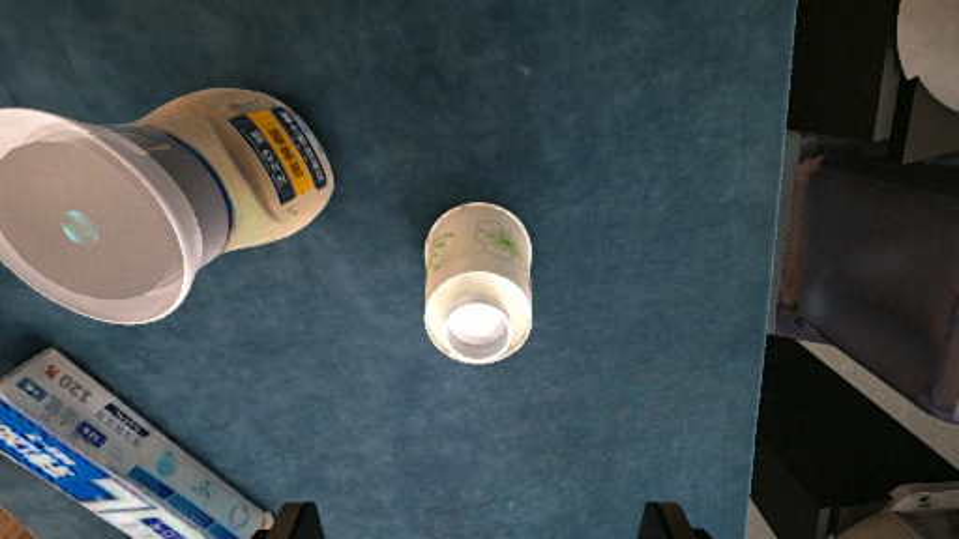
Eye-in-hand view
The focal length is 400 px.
For my lab report, what is the width of the white bottle cap at (480, 341) (inches)?
=> 1.3 in.
How far is the cream bottle at (285, 184) from the white bottle cap at (480, 341) (inches)?
=> 4.8 in.
